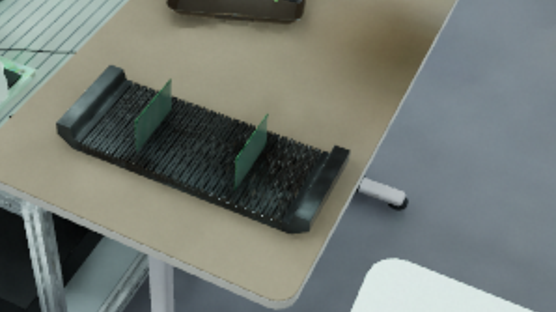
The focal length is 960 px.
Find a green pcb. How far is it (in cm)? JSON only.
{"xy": [153, 109], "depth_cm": 166.0}
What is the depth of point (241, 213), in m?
1.584
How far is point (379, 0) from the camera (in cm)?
204.7
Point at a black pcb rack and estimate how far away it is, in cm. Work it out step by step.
Location: (278, 180)
Edges: (74, 104), (329, 195)
Apparent span = sqrt((329 - 74)^2 + (195 - 104)^2) = 271 px
Physical span ≈ 48.1 cm
Depth = focal length * physical span / apparent span = 960 * 48.1 / 271 = 170.4 cm
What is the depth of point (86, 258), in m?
2.485
